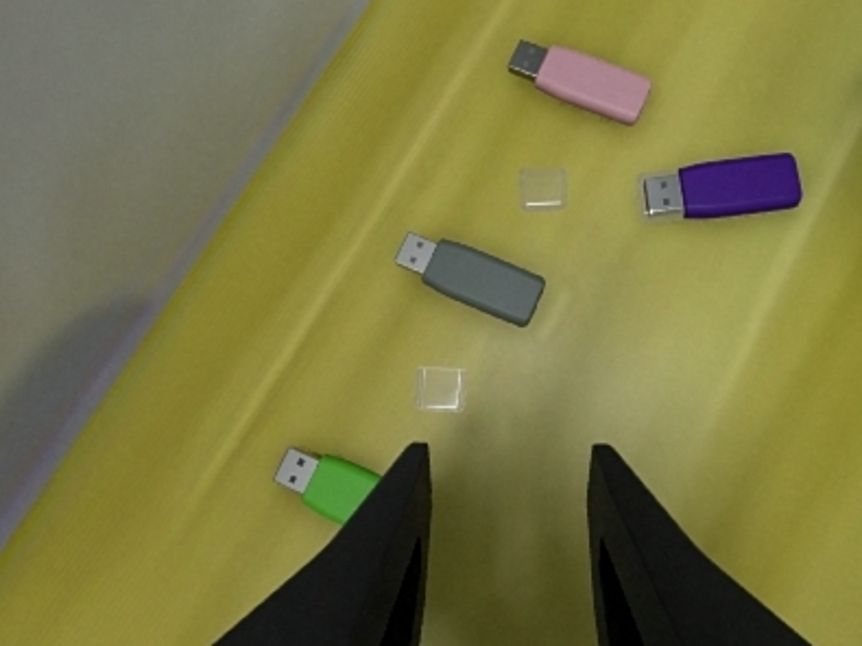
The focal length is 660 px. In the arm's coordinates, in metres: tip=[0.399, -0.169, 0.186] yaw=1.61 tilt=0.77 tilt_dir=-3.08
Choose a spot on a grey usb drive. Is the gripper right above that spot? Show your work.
Grey usb drive: pixel (479, 276)
Spot straight below the gripper: (512, 460)
Gap right in the picture ~ -0.012 m
Gap up in the picture ~ 0.061 m
Picture right, in the arm's axes = (cos(yaw), sin(yaw)) = (cos(1.61), sin(1.61)) = (-0.039, 0.999)
Picture up, in the arm's axes = (-sin(yaw), cos(yaw)) = (-0.999, -0.039)
Move = gap right * picture right + gap up * picture up = -0.012 * (-0.039, 0.999) + 0.061 * (-0.999, -0.039) = (-0.060, -0.014) m
Target = tip + move = (0.399, -0.169) + (-0.060, -0.014) = (0.339, -0.183) m
Distance to move = sqrt((-0.060)**2 + (-0.014)**2) = 0.062 m
Lined up (within 0.02 m)? 0.062 >= 0.02, so no
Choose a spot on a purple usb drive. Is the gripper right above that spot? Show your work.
Purple usb drive: pixel (745, 177)
Spot straight below the gripper: (512, 460)
Gap right in the picture ~ 0.078 m
Gap up in the picture ~ 0.095 m
Picture right, in the arm's axes = (cos(yaw), sin(yaw)) = (cos(1.61), sin(1.61)) = (-0.039, 0.999)
Picture up, in the arm's axes = (-sin(yaw), cos(yaw)) = (-0.999, -0.039)
Move = gap right * picture right + gap up * picture up = 0.078 * (-0.039, 0.999) + 0.095 * (-0.999, -0.039) = (-0.098, 0.074) m
Target = tip + move = (0.399, -0.169) + (-0.098, 0.074) = (0.301, -0.095) m
Distance to move = sqrt((-0.098)**2 + 0.074**2) = 0.123 m
Lined up (within 0.02 m)? 0.123 >= 0.02, so no
